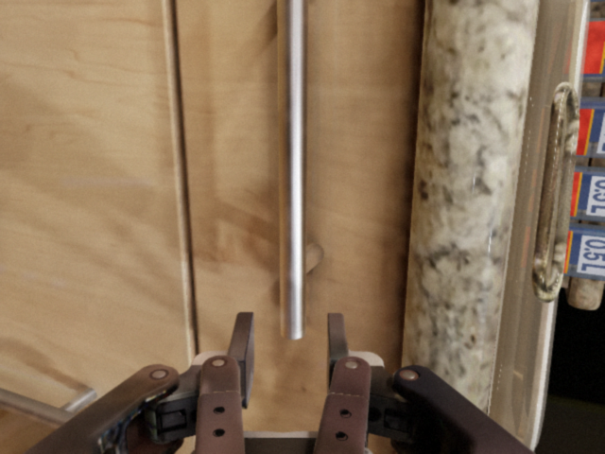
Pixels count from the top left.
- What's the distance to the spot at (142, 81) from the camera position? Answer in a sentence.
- The distance between the camera and the spot at (142, 81) comes out to 9.9 in.
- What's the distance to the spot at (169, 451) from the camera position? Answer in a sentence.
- The distance between the camera and the spot at (169, 451) comes out to 6.1 in.
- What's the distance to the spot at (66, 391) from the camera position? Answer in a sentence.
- The distance between the camera and the spot at (66, 391) comes out to 13.7 in.
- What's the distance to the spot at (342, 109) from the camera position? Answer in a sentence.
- The distance between the camera and the spot at (342, 109) comes out to 8.5 in.
